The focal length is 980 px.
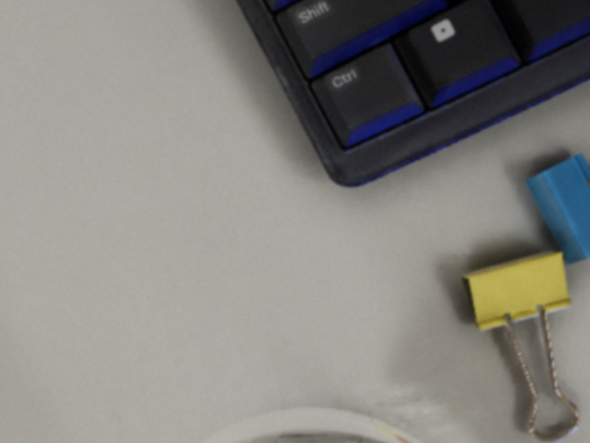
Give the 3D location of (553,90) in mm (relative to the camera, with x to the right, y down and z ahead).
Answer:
(67, -34, 256)

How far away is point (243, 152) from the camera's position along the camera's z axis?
0.885ft

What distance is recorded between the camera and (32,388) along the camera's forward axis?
0.869 feet

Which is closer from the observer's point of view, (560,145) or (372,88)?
(372,88)

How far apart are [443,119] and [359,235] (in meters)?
0.039

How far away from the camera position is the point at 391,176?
0.882 ft

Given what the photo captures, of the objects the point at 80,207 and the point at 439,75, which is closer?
the point at 439,75

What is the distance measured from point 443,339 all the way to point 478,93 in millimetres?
66

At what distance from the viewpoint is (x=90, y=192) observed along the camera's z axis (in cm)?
26.9

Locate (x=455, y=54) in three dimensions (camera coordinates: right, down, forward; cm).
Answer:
(4.0, -4.2, 24.7)

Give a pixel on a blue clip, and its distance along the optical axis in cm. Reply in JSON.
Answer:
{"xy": [564, 209], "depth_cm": 25.6}

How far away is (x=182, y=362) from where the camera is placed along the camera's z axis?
0.265 m

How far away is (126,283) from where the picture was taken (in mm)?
267

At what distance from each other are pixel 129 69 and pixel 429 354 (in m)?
0.113

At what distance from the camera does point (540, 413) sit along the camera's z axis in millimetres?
263

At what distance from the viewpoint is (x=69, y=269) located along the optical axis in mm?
268

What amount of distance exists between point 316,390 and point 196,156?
0.071m

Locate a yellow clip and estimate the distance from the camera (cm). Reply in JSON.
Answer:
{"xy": [521, 297], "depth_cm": 25.8}

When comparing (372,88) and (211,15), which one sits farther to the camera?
(211,15)
